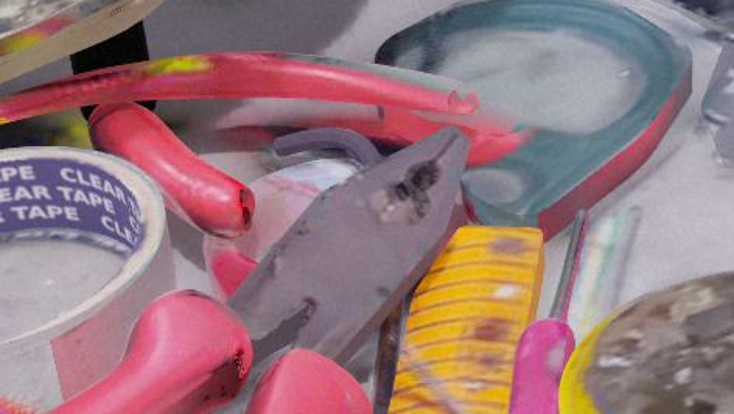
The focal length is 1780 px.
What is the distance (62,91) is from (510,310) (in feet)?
0.491

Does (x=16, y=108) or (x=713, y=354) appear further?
(x=16, y=108)

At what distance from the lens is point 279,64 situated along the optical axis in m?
0.515

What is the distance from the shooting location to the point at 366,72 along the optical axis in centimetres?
50.7

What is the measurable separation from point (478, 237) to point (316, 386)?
0.091 metres

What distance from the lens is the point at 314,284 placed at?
17.10 inches

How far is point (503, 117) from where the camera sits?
0.525 m

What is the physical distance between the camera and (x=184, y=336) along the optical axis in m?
0.407

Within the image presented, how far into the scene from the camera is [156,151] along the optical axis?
495 millimetres

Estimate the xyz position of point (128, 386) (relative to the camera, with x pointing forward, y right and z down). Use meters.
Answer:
(0.400, -0.053, 0.040)

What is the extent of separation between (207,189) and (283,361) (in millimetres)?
79

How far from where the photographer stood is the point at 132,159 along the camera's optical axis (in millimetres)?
499

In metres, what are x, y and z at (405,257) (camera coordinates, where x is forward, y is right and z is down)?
(0.446, 0.010, 0.013)

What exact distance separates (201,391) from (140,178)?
0.100 m

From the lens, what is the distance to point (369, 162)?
482mm
